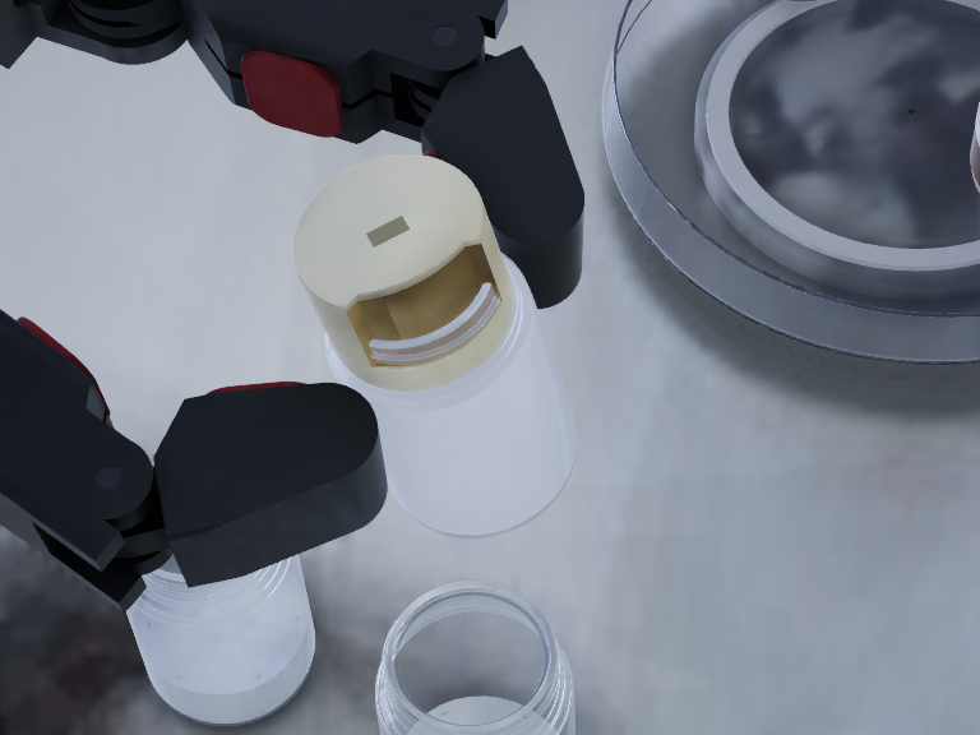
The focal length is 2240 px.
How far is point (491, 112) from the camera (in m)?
0.570
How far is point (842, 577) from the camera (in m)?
0.704
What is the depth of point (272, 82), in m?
0.590
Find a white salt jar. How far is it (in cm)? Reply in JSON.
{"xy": [513, 444], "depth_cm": 56.1}
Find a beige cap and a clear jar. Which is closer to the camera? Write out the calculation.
Beige cap: at (365, 230), depth: about 52.6 cm
Clear jar: at (447, 638), depth: about 63.7 cm
Compare the depths: 52.6 < 63.7
Closer: beige cap
